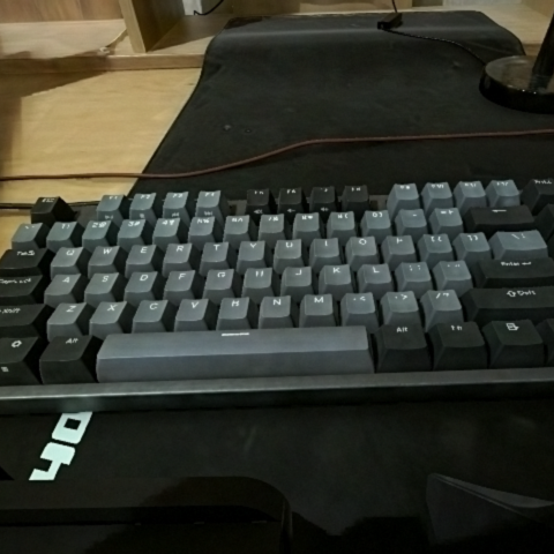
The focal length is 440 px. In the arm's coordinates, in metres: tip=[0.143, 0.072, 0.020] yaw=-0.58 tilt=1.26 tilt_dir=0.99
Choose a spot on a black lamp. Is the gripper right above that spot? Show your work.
Black lamp: at (549, 81)
Going straight down, the gripper lands at: (320, 504)
Gap right in the image: about 0.235 m
Gap up in the image: about 0.384 m
Image right, in the arm's axes = (cos(yaw), sin(yaw)) = (cos(-0.58), sin(-0.58)) = (0.836, -0.548)
Image up, in the arm's axes = (-sin(yaw), cos(yaw)) = (0.548, 0.836)
Move = gap right * image right + gap up * image up = 0.235 * (0.836, -0.548) + 0.384 * (0.548, 0.836) = (0.407, 0.192) m
Target = tip + move = (0.143, 0.072) + (0.407, 0.192) = (0.550, 0.264) m
Distance to move = sqrt(0.407^2 + 0.192^2) = 0.450 m
Lined up (within 0.02 m)? 0.450 >= 0.02, so no
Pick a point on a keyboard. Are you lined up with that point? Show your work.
Keyboard: at (404, 301)
Going straight down, the gripper lands at: (320, 504)
Gap right in the image: about 0.040 m
Gap up in the image: about 0.075 m
Image right, in the arm's axes = (cos(yaw), sin(yaw)) = (cos(-0.58), sin(-0.58)) = (0.836, -0.548)
Image up, in the arm's axes = (-sin(yaw), cos(yaw)) = (0.548, 0.836)
Move = gap right * image right + gap up * image up = 0.040 * (0.836, -0.548) + 0.075 * (0.548, 0.836) = (0.075, 0.041) m
Target = tip + move = (0.143, 0.072) + (0.075, 0.041) = (0.218, 0.113) m
Distance to move = sqrt(0.075^2 + 0.041^2) = 0.085 m
Lined up (within 0.02 m)? 0.085 >= 0.02, so no
